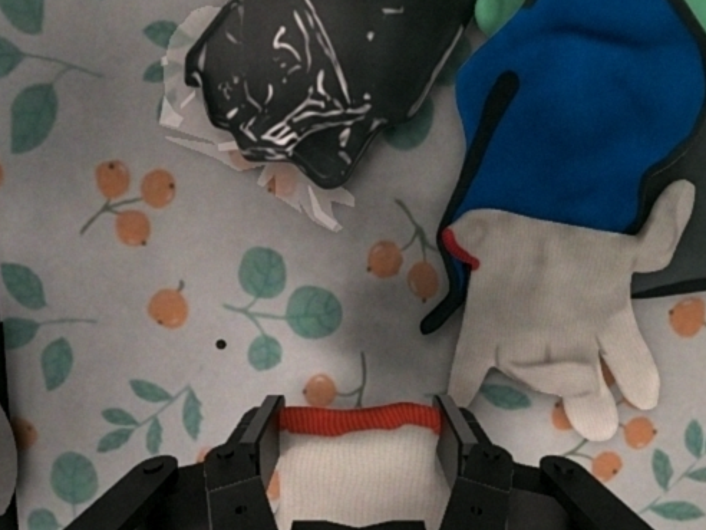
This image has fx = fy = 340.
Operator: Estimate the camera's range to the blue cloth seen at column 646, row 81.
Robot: approx. 17.3 centimeters
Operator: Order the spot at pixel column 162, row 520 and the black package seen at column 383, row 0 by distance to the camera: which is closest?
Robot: the spot at pixel column 162, row 520
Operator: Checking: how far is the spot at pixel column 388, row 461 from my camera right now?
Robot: approx. 13.0 centimeters
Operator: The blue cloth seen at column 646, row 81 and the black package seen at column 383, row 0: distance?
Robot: approx. 14.0 centimeters
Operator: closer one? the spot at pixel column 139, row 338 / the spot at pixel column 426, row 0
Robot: the spot at pixel column 426, row 0
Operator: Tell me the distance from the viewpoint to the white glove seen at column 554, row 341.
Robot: approx. 19.2 centimeters
